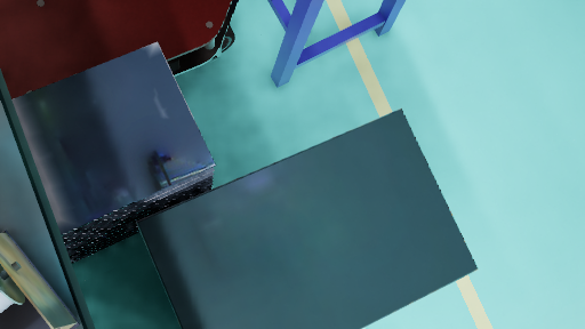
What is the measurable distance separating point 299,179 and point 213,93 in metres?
0.491

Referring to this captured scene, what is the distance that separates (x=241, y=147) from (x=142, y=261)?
32.5cm

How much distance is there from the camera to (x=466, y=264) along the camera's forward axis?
3.020 ft

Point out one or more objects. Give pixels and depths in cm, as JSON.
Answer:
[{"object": "dark grey-green box", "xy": [328, 215], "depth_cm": 90.0}]

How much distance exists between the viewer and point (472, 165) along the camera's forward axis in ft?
4.530

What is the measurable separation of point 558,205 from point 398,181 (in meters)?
0.669

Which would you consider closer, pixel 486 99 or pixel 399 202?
pixel 399 202

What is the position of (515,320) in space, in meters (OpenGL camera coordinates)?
(0.513, -0.358, -1.334)

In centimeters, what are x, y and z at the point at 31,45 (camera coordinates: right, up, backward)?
(-42.5, 19.4, -94.7)

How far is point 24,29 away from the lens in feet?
3.115

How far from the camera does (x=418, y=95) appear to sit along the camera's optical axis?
1.389m

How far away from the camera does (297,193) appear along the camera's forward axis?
2.948 feet

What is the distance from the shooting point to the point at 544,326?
1.342m

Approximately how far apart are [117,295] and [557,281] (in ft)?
3.276

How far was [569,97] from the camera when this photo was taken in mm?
1449

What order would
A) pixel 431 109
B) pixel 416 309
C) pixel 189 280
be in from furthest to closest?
pixel 431 109
pixel 416 309
pixel 189 280

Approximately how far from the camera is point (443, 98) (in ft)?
4.585

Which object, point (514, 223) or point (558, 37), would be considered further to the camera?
point (558, 37)
